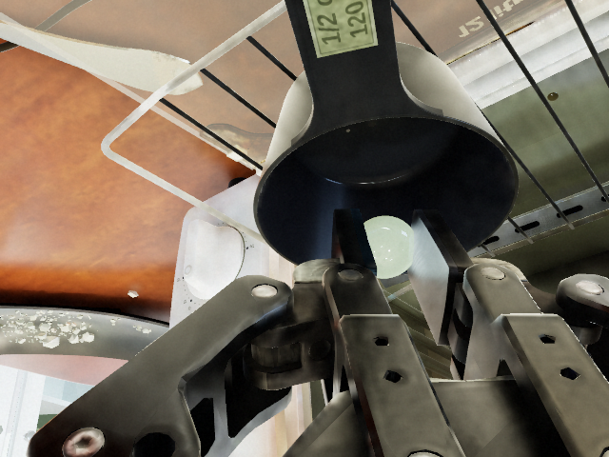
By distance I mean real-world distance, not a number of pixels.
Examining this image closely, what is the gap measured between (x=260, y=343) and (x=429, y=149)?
0.13m

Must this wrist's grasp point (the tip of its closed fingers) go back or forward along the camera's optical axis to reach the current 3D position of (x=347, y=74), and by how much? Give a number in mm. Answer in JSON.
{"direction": "back", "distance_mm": 33}

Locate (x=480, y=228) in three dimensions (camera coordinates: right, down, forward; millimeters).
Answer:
(61, 0, 211)

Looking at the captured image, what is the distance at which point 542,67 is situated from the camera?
24.2 centimetres

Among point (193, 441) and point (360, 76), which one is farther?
point (360, 76)

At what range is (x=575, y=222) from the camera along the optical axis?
28.5 centimetres

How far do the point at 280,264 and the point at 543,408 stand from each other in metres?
0.21

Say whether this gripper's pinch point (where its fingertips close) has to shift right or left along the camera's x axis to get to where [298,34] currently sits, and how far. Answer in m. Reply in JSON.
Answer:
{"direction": "left", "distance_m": 0.024}

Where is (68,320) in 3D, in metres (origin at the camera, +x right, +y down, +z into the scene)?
(-0.191, 0.074, 0.488)

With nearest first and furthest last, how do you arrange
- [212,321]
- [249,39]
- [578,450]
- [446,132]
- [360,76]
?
[578,450] → [212,321] → [360,76] → [249,39] → [446,132]

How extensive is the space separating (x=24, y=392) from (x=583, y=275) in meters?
2.02

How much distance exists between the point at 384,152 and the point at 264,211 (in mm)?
57

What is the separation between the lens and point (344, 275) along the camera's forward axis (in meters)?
0.13

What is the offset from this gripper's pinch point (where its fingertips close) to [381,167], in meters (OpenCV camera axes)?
(0.007, -0.028, 0.059)

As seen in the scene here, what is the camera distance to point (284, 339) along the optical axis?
4.75 inches

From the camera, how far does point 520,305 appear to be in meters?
0.12

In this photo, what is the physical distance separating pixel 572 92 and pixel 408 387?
0.23m

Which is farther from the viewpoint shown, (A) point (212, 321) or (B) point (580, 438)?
(A) point (212, 321)

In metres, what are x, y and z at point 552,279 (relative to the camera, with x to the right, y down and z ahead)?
(0.172, 0.035, 0.420)

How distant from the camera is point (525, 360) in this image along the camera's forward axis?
95 millimetres

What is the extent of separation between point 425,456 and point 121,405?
0.147 feet

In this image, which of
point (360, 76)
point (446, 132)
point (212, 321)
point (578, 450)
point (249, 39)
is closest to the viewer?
point (578, 450)

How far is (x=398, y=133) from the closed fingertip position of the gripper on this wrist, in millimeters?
59

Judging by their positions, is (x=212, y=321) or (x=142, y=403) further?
(x=212, y=321)

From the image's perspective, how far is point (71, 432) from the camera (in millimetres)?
85

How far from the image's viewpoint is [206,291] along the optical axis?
0.30 m

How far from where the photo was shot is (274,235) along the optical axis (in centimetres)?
20.7
